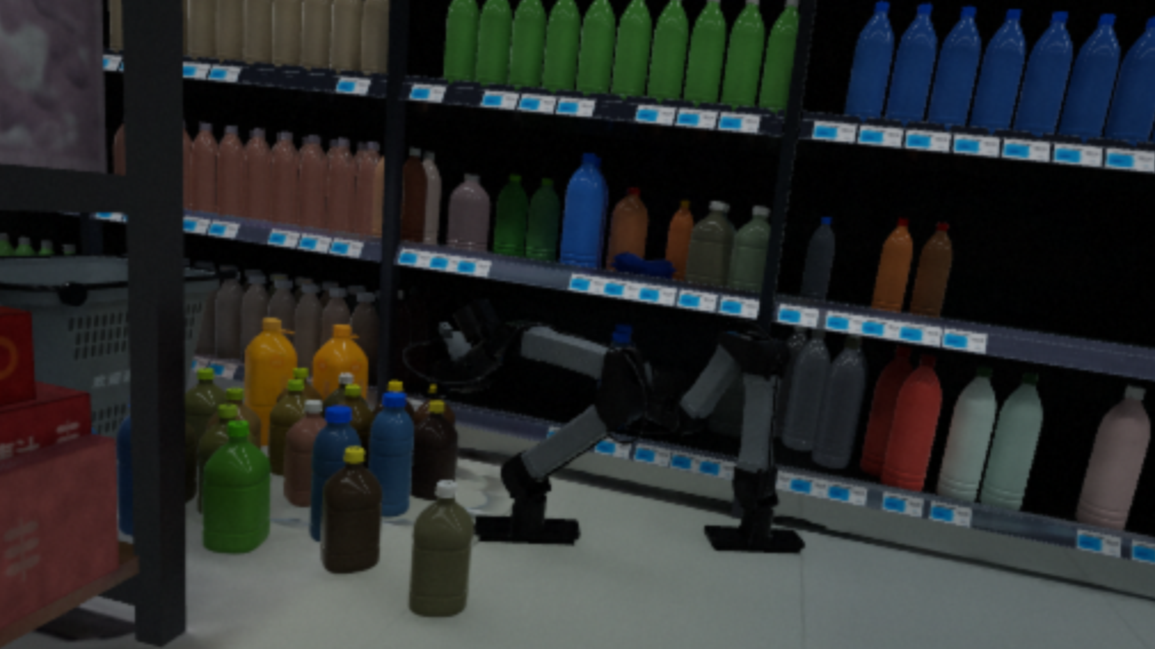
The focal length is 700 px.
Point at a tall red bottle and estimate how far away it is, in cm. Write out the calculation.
Position in the image: (915, 421)
Opposite edges: (900, 488), (926, 365)
Span in the image = √((926 - 900)² + (488 - 365)²) = 126 px
True span ≈ 27.1 cm
Depth = focal length · true span / span in the image = 700 · 27.1 / 126 = 150.6 cm
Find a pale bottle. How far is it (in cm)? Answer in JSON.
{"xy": [463, 222], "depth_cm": 174.2}
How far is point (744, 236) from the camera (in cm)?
150.5
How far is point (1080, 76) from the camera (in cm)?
130.2
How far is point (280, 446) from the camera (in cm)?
146.0
